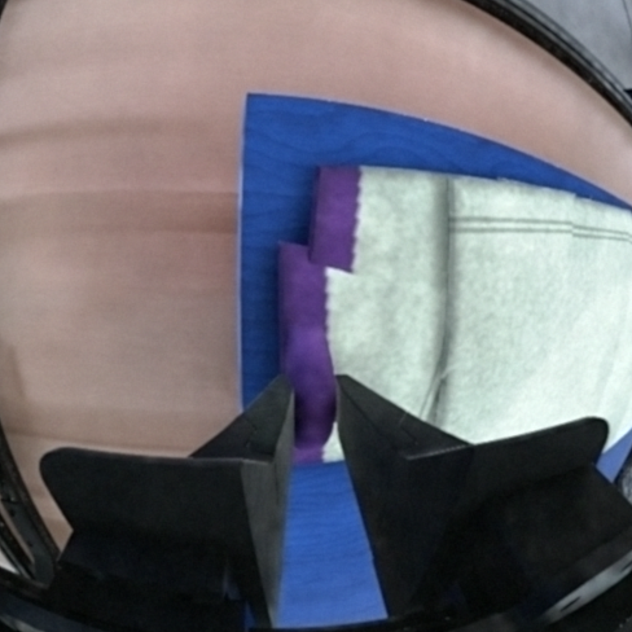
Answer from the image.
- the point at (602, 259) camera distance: 140 mm.
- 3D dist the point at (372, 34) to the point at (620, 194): 341 mm.
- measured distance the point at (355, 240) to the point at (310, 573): 187 mm.
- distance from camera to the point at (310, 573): 161 mm.
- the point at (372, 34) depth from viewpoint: 159 mm.
